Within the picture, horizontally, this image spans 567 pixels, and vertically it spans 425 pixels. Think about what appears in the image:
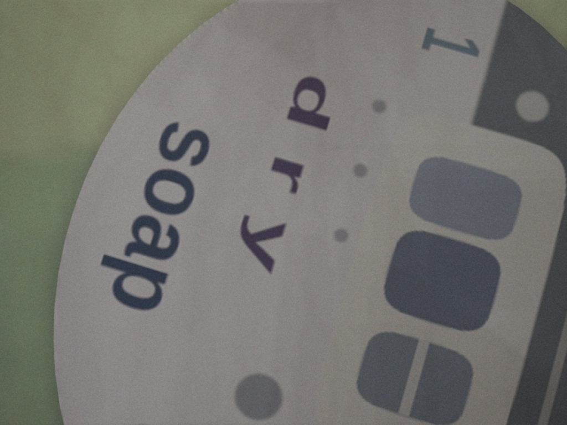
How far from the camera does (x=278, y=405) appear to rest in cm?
3.9

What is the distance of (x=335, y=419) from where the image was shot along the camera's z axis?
39mm

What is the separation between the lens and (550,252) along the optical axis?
0.040 m

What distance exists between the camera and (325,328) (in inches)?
1.55

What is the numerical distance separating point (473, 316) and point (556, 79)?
0.016 metres

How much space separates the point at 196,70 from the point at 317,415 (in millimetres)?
24

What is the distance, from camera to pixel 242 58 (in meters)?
0.041

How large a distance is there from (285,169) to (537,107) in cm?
1.7

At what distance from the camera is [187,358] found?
0.039 metres

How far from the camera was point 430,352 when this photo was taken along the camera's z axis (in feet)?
0.128

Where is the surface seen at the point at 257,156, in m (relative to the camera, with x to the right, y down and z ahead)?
(-0.002, -0.004, 0.040)

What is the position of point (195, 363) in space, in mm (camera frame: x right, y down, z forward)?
(-6, 10, 39)

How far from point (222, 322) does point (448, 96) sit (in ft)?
0.068

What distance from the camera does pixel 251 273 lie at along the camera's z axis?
0.130ft

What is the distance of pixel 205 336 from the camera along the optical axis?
3.9 centimetres

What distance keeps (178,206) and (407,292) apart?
16mm

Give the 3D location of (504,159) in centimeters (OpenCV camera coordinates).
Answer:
(1.4, -0.3, 4.0)
